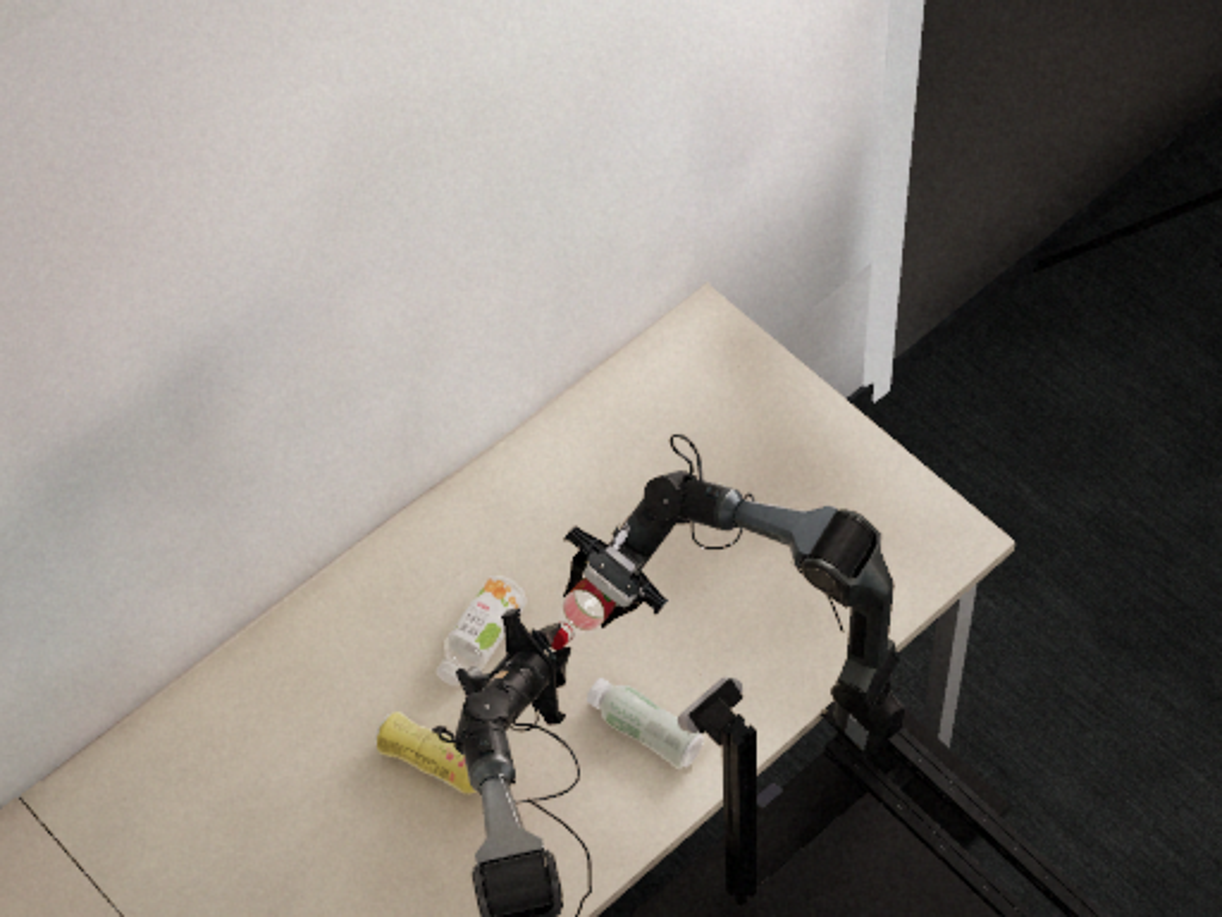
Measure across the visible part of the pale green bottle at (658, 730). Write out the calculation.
Actual span ≈ 16.7 cm
Endpoints: (599, 691), (696, 756)
Span in the image = √((696 − 599)² + (756 − 691)²) = 117 px
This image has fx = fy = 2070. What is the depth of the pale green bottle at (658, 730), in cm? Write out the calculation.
Distance = focal length × actual span ÷ span in the image = 2070 × 16.7 ÷ 117 = 295.5 cm
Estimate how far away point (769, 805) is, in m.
2.963
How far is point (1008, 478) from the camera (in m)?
4.073
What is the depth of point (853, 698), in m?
2.804
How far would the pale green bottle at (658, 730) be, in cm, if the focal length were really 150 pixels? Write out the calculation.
Distance = focal length × actual span ÷ span in the image = 150 × 16.7 ÷ 117 = 21.4 cm
